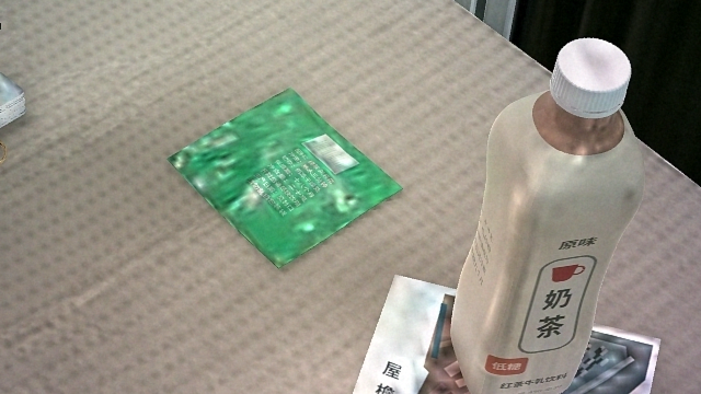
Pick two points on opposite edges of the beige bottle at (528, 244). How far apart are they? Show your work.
Real size ≈ 6.4 cm
Edges: (476, 234), (610, 262)
Size in pixels = √((610 − 476)² + (262 − 234)²) = 137 px
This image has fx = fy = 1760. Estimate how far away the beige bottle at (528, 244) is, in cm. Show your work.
Depth = focal length × real size ÷ size in pixels = 1760 × 6.4 ÷ 137 = 82.2 cm
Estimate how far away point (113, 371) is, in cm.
85.6
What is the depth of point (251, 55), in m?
1.016
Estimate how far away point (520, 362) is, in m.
0.827
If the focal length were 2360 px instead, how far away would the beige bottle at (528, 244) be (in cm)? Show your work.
Depth = focal length × real size ÷ size in pixels = 2360 × 6.4 ÷ 137 = 110.2 cm
